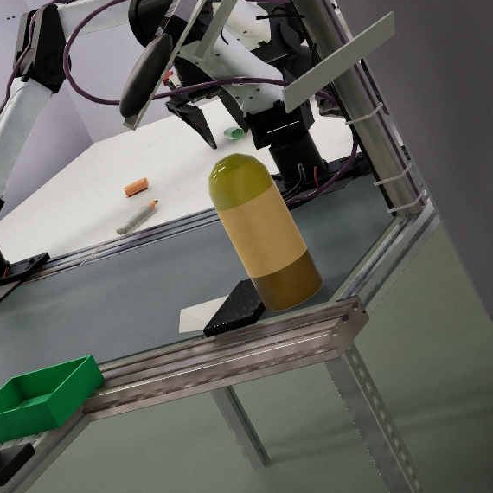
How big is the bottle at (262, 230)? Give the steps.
Physical size ~ 18.8 cm
Opposite edges: (225, 156), (299, 304)
Size in pixels = sqrt((299 - 225)**2 + (304 - 156)**2) = 165 px
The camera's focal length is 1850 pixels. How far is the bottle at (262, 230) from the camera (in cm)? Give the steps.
Depth = focal length * physical size / size in pixels = 1850 * 18.8 / 165 = 210.8 cm
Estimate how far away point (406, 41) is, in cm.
227.3
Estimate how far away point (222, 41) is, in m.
2.44
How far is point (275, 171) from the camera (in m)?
2.78
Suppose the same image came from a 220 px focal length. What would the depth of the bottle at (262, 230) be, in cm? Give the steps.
Depth = focal length * physical size / size in pixels = 220 * 18.8 / 165 = 25.1 cm
